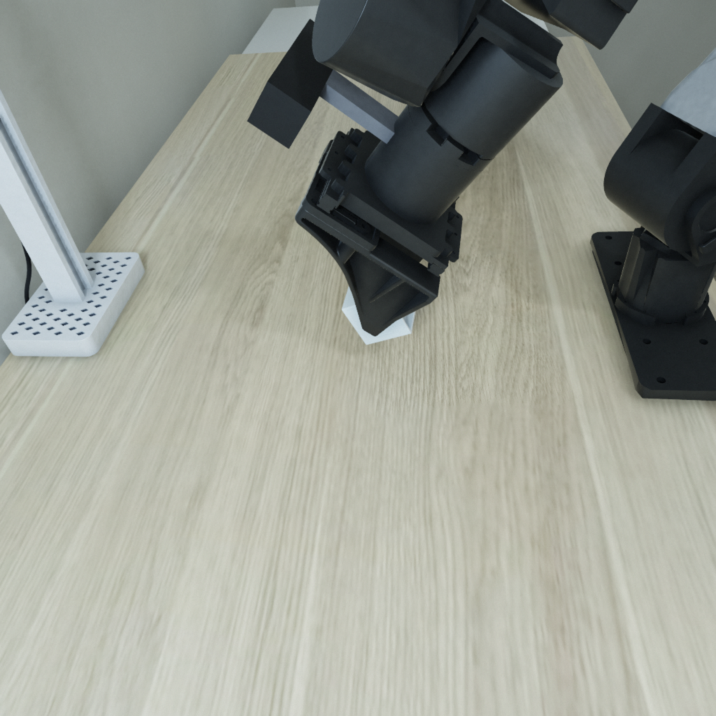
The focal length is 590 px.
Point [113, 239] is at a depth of 63.7 cm.
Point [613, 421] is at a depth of 41.1 cm.
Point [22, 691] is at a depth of 31.4 cm.
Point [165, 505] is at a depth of 39.0 cm.
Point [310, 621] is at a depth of 32.9 cm.
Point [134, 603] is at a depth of 34.4 cm.
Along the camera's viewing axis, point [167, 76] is 88.2 cm out.
